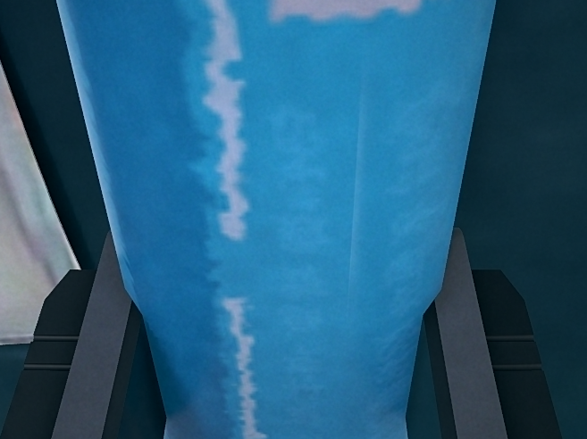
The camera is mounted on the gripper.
Does point (521, 153) sit beyond the 30cm mark from the camera?
=> No.
Does point (168, 337) sit beyond the 4cm mark from the camera?
=> Yes.
Does point (207, 400) sit beyond the 6cm mark from the camera?
=> Yes.
Does point (155, 101) sit beyond the 10cm mark from the camera?
=> No.
Does point (417, 310) sit beyond the 3.5cm mark from the camera?
=> Yes.
